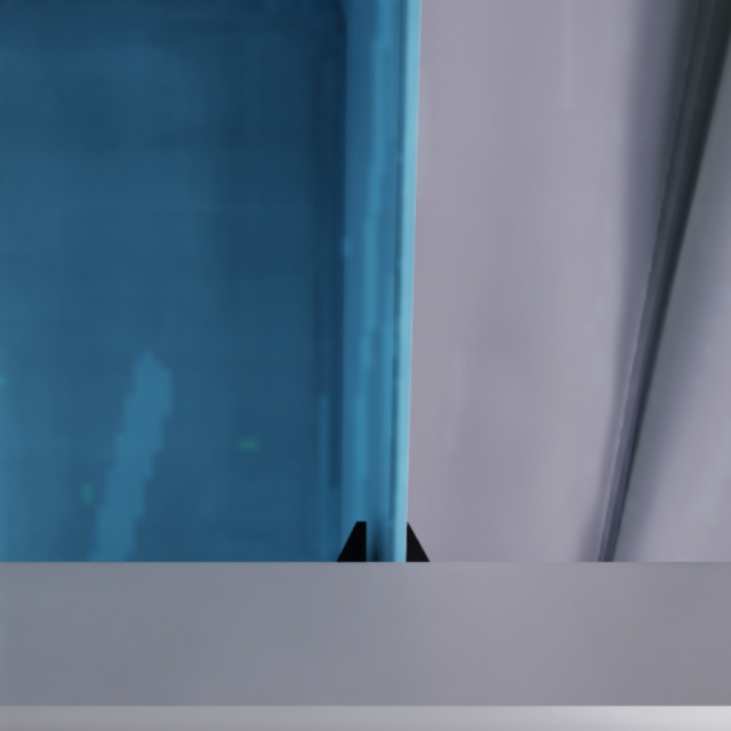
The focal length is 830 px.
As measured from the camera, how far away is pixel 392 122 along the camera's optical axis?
10.7 centimetres

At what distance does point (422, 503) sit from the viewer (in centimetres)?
30.4

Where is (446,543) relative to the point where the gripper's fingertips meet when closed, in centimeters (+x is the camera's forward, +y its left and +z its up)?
(17.9, -2.8, -3.8)

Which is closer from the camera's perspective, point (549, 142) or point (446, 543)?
point (549, 142)

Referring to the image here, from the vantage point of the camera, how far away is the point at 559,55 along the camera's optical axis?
248 millimetres

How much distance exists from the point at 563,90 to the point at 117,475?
0.172 meters

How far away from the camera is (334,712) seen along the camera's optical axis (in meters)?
0.018

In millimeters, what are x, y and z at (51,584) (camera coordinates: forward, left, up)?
(24, 9, -6)

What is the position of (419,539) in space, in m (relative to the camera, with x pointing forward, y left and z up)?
(0.309, -0.020, -0.065)

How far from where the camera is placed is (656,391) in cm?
28.7

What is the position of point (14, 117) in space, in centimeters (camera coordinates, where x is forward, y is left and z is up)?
(18.9, 8.0, 5.7)

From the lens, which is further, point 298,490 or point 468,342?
point 468,342

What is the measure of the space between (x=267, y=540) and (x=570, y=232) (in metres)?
0.140

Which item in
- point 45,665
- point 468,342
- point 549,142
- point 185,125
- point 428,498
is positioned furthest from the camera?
point 428,498

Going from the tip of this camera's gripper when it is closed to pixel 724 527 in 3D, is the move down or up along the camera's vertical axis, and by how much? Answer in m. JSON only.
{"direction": "down", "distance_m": 0.031}

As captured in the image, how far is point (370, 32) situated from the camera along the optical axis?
130 millimetres

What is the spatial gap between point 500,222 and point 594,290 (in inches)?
1.59

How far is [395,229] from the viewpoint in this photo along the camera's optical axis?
0.096m

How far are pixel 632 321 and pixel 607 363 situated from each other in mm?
17

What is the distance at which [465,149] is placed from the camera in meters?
0.257

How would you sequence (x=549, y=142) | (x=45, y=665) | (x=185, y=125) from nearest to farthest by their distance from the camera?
1. (x=45, y=665)
2. (x=185, y=125)
3. (x=549, y=142)

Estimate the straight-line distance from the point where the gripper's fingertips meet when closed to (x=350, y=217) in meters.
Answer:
0.071

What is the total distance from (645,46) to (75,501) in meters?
0.209

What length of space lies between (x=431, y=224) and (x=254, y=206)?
0.088 meters

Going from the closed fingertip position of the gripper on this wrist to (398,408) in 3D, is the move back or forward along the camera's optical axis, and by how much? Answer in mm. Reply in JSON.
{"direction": "back", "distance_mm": 33}

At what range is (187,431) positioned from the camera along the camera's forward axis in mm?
202

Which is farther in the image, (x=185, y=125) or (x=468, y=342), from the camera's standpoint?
(x=468, y=342)
